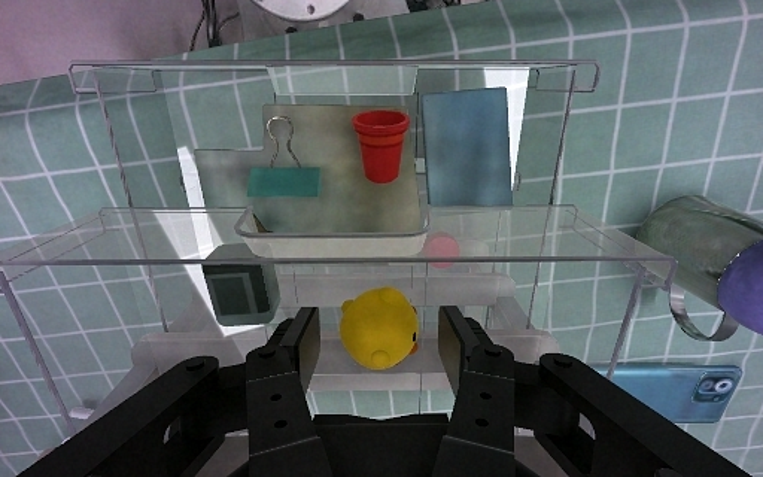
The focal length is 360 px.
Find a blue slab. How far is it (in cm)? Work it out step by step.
Location: (459, 131)
Edges: (423, 150), (509, 145)
Size in the image = sqrt((509 - 423)^2 + (150 - 145)^2) = 86 px
True size ≈ 4.6 cm
Distance from the camera = focal length * true size / size in the image = 360 * 4.6 / 86 = 19.3 cm
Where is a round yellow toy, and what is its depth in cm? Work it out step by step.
Location: (380, 315)
Edges: (344, 345), (416, 311)
Size in the image = sqrt((416 - 344)^2 + (345 - 311)^2) = 80 px
True size ≈ 3.4 cm
Distance from the camera = focal length * true size / size in the image = 360 * 3.4 / 80 = 15.3 cm
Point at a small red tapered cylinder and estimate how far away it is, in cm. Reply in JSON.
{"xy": [389, 139], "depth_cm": 17.1}
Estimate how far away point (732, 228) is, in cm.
23.6
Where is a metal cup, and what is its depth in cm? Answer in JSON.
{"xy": [704, 240], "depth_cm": 24.5}
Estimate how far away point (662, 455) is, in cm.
6.8
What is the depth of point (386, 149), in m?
0.175
